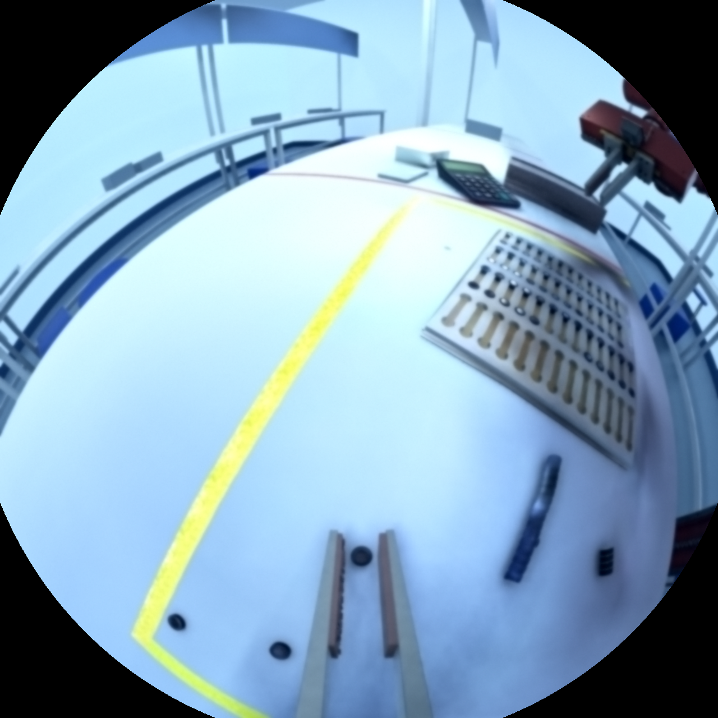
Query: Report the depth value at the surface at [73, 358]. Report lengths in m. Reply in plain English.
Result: Close to 0.177 m.
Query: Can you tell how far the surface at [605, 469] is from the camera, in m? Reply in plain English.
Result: 0.124 m.
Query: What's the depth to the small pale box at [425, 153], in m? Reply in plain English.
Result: It's roughly 0.438 m from the lens.
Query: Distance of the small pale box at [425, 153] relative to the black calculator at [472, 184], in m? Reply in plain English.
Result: Close to 0.160 m.
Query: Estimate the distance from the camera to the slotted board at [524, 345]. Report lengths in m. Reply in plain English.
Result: It's 0.185 m away.
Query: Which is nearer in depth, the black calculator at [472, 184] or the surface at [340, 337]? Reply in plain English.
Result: It's the surface at [340, 337].
